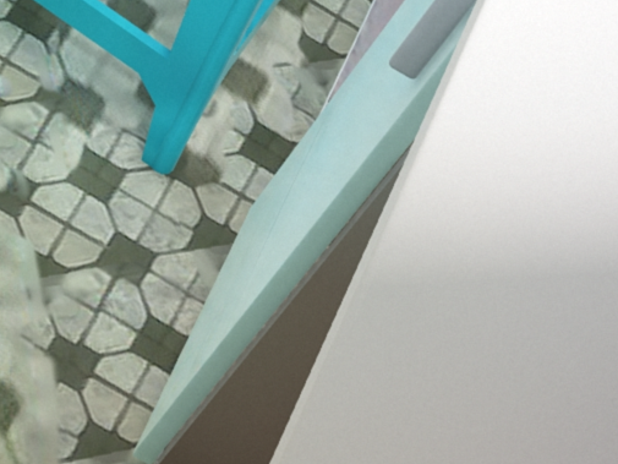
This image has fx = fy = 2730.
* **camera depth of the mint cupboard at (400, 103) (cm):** 184
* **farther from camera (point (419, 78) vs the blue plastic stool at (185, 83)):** blue plastic stool at (185, 83)
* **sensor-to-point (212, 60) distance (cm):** 238
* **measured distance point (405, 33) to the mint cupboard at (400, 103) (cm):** 19
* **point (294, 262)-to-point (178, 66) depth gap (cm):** 43
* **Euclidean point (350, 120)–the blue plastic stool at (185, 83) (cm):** 39
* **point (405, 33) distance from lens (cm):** 202
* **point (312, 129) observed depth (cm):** 227
